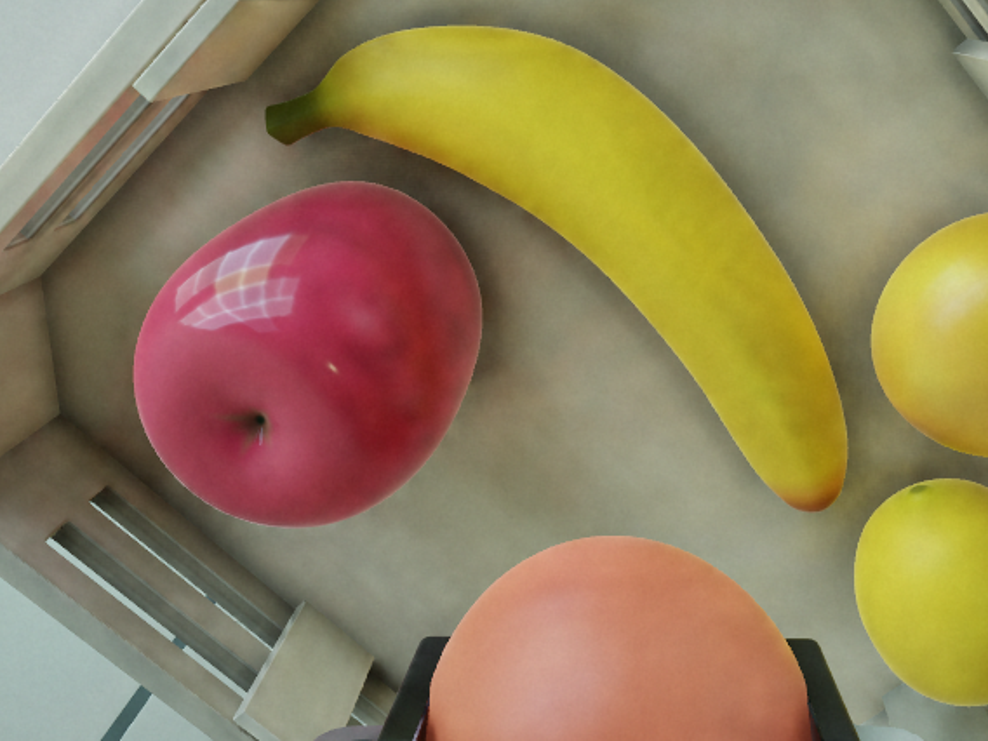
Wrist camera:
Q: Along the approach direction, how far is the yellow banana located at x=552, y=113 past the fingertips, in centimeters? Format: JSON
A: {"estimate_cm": 3.6}
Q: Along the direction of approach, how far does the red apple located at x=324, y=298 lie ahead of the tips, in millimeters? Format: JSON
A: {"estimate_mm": 16}
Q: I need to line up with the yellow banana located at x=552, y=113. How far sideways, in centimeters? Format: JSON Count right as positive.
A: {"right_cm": -1.5}
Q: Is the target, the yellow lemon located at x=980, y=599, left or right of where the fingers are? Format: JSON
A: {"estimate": "right"}
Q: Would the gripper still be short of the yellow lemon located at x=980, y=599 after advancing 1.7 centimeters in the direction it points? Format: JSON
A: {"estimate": true}
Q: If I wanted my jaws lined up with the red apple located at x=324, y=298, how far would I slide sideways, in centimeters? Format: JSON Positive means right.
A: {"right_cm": -6.3}
